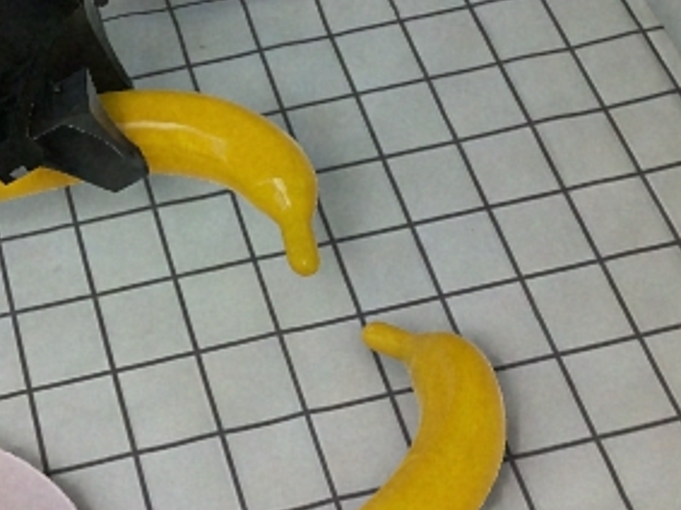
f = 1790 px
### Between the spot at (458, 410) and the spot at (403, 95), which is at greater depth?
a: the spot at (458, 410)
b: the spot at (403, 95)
b

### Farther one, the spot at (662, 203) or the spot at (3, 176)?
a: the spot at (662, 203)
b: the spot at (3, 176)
a

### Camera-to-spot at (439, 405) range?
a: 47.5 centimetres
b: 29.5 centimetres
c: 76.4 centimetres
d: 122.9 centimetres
c

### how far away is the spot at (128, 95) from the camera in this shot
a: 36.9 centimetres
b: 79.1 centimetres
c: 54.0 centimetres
b

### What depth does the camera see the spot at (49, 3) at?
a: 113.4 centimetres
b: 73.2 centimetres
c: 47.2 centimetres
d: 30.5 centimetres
b

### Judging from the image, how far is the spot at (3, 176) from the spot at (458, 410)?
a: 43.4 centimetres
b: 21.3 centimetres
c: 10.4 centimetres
b

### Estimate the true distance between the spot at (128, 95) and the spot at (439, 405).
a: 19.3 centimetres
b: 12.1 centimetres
a

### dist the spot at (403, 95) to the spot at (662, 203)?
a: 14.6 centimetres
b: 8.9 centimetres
a

